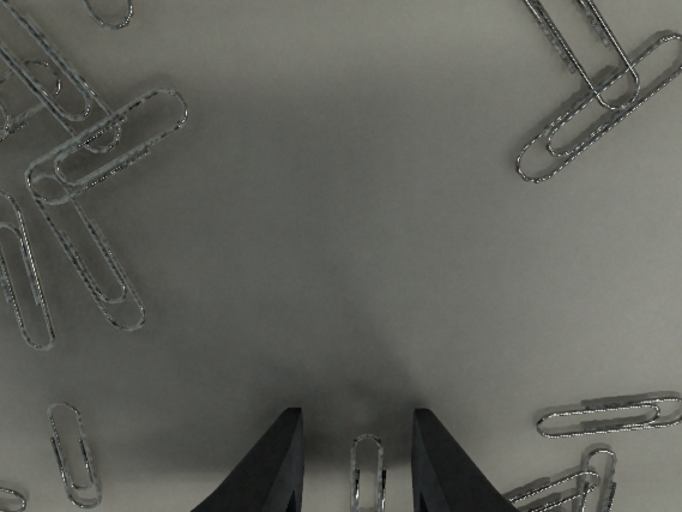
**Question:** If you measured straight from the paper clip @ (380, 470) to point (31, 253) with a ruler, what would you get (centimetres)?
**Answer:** The distance is about 7.4 cm.

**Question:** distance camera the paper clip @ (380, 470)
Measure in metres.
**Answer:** The paper clip @ (380, 470) sits about 0.111 m away.

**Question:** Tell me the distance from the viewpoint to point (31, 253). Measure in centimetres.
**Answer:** Point (31, 253) sits about 8.9 cm away.

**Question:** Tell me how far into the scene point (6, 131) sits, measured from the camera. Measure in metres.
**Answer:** Estimated at 0.082 m.

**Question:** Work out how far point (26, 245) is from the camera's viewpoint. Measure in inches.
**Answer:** 3.5 in, roughly.

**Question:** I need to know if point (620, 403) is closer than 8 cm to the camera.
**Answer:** no

